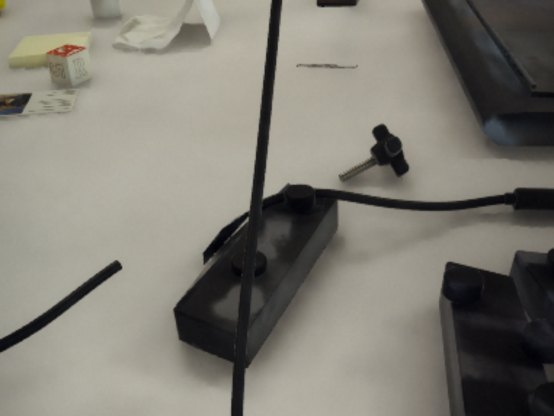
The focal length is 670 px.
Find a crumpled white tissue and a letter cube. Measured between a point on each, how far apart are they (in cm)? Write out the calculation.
Crumpled white tissue: pixel (162, 29), depth ~ 76.0 cm
Letter cube: pixel (64, 67), depth ~ 64.0 cm
Offset in the image plane ~ 10.6 cm
Depth offset = 76.0 - 64.0 = 12.0 cm
Straight-line distance = sqrt(offset in the image plane**2 + depth offset**2) = sqrt(10.6**2 + 12.0**2) = 16.0 cm
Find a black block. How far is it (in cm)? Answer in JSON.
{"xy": [509, 354], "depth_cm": 27.5}
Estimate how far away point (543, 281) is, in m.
0.321
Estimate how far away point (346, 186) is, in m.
0.452
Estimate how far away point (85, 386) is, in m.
0.311
